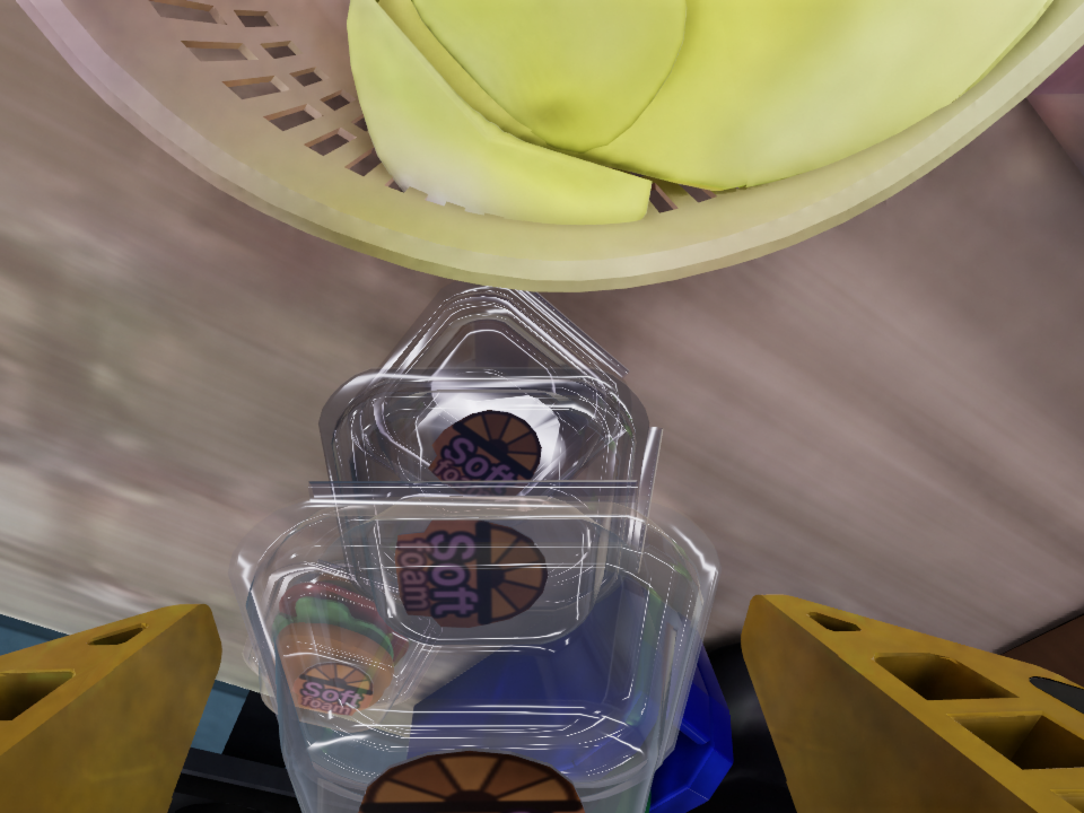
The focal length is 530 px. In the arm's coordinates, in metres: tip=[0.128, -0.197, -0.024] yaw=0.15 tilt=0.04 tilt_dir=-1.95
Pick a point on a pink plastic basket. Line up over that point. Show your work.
Pink plastic basket: at (121, 57)
Going straight down, the gripper lands at: (485, 537)
Gap right in the picture ≈ -0.061 m
Gap up in the picture ≈ 0.087 m
Picture right, in the arm's axes = (cos(yaw), sin(yaw)) = (cos(0.15), sin(0.15)) = (0.989, 0.149)
Picture up, in the arm's axes = (-sin(yaw), cos(yaw)) = (-0.149, 0.989)
Move = gap right × picture right + gap up × picture up = -0.061 × (0.989, 0.149) + 0.087 × (-0.149, 0.989) = (-0.073, 0.077) m
Target = tip + move = (0.128, -0.197) + (-0.073, 0.077) = (0.055, -0.120) m
Length of the move = √((-0.073)² + 0.077²) = 0.106 m
Lined up before the move (within 0.02 m)? 0.106 ≥ 0.02, so no
